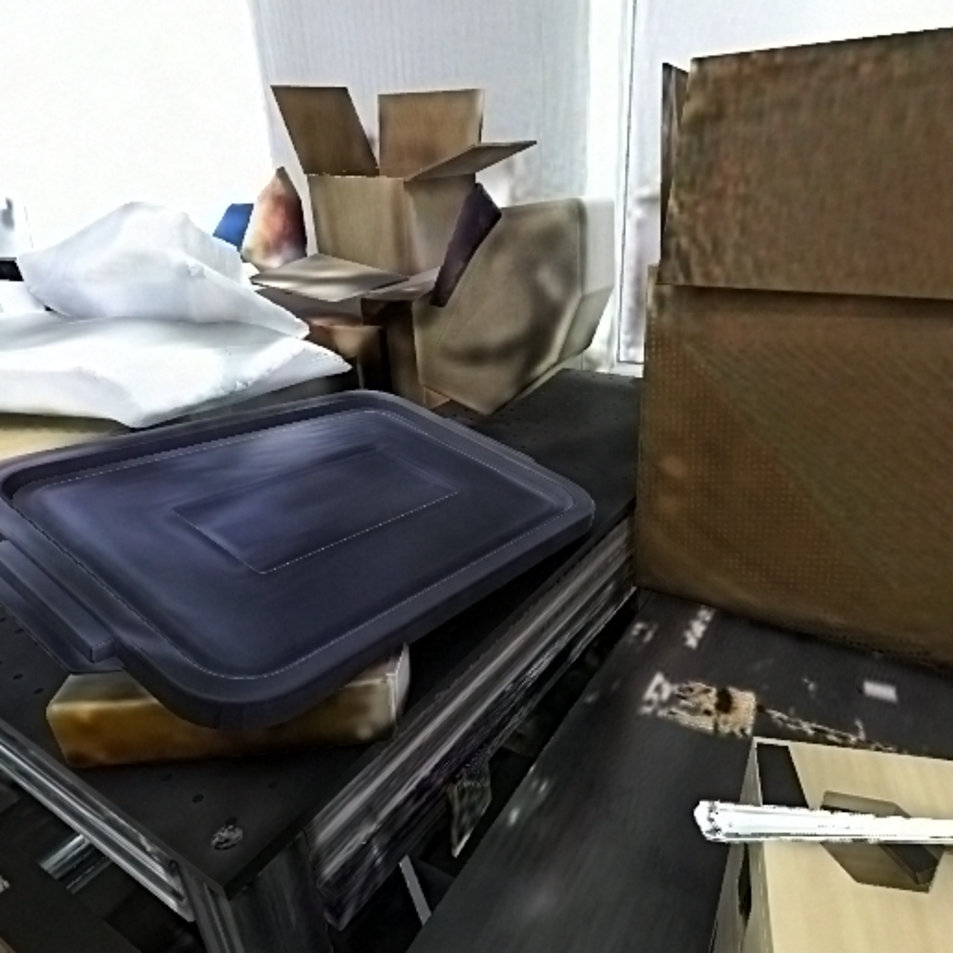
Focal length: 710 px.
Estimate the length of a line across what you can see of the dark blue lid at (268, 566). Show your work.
Real span ≈ 37.5 cm
Edges: (12, 616), (593, 503)
Span in the image = √((593 - 12)² + (616 - 503)²) = 592 px
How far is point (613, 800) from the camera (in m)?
0.429
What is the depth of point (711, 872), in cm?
38.3
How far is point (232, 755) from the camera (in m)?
0.363
